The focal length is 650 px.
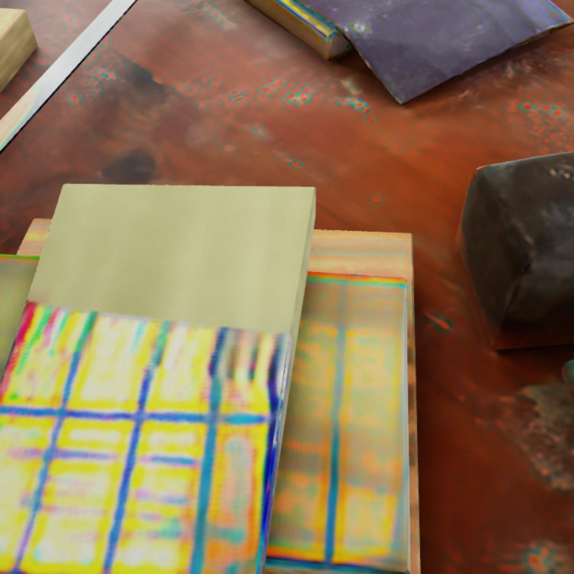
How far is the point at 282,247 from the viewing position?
16.1cm

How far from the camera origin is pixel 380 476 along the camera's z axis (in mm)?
136

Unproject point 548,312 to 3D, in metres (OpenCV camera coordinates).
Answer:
(0.072, 0.007, 0.178)

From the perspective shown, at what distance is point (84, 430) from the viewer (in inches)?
5.10

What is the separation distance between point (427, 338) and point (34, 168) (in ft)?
0.543

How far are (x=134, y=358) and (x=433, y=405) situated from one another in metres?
0.089

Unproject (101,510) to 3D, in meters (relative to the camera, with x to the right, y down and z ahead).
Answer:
(-0.034, 0.041, 0.119)

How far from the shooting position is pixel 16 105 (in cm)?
25.7

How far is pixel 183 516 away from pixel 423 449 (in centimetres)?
8.1

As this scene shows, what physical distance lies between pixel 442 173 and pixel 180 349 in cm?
14.5

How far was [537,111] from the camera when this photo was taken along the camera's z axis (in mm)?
268

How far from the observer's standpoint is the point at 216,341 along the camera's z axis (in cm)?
14.2

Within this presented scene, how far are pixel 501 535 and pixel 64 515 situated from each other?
10.5cm

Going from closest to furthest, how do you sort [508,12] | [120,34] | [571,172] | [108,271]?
[108,271] → [571,172] → [508,12] → [120,34]

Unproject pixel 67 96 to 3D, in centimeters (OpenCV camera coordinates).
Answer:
(-9.6, -8.4, 28.5)

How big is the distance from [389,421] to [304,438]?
0.019 m

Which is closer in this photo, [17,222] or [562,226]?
[562,226]

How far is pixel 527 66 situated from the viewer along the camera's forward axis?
0.288m

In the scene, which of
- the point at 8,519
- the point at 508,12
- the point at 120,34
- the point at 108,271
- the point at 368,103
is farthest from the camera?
the point at 120,34

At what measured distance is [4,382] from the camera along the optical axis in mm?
139

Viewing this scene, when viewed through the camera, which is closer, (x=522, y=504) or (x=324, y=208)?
(x=522, y=504)

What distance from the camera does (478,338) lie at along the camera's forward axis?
0.651 ft

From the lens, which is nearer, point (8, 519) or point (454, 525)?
point (8, 519)
